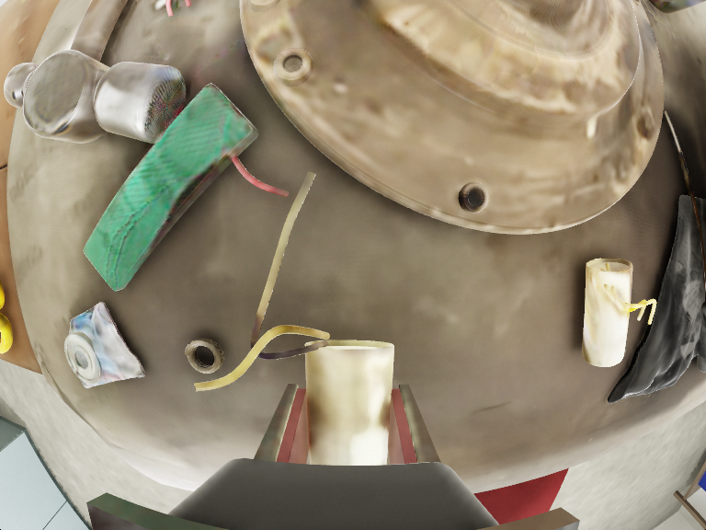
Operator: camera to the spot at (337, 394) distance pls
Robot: 0.090 m
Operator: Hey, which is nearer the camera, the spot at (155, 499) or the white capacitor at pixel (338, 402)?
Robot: the white capacitor at pixel (338, 402)
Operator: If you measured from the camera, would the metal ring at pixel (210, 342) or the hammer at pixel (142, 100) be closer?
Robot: the hammer
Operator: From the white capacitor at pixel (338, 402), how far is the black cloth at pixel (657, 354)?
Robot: 0.212 m
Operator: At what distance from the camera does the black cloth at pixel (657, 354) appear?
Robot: 0.139 m
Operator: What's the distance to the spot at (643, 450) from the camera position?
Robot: 0.801 m
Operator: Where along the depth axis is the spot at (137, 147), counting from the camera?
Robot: 0.129 m
